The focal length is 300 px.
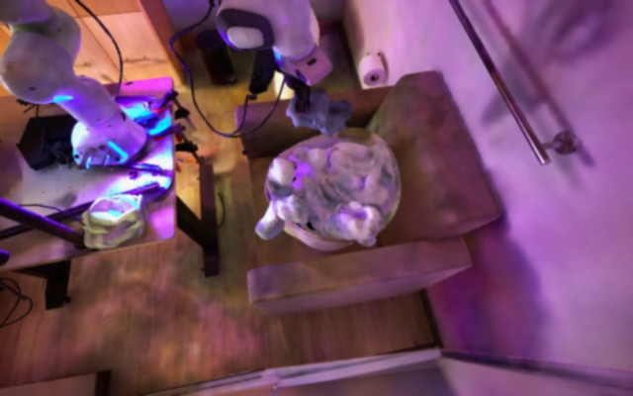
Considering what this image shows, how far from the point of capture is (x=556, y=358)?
745 mm

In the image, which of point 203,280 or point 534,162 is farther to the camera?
point 203,280

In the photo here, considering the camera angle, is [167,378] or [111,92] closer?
[111,92]

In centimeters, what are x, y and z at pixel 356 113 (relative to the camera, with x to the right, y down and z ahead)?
(16.2, -34.1, 121.0)

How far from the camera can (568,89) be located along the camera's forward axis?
60.9cm

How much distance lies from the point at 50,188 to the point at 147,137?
1.076 ft

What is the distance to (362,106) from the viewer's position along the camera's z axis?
1.189 m

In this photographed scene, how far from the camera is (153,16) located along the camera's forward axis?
1.770m

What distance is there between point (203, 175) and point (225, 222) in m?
0.301

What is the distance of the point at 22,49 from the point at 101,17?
1.348 m

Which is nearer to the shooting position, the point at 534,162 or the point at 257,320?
the point at 534,162

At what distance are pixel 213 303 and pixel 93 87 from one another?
1.117 m

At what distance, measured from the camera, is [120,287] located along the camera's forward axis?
1.557 metres

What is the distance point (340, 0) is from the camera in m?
2.179

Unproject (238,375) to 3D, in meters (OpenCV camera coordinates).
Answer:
(-0.350, 0.799, 1.351)

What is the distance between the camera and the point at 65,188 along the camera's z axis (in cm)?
95.7

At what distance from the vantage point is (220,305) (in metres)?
1.526
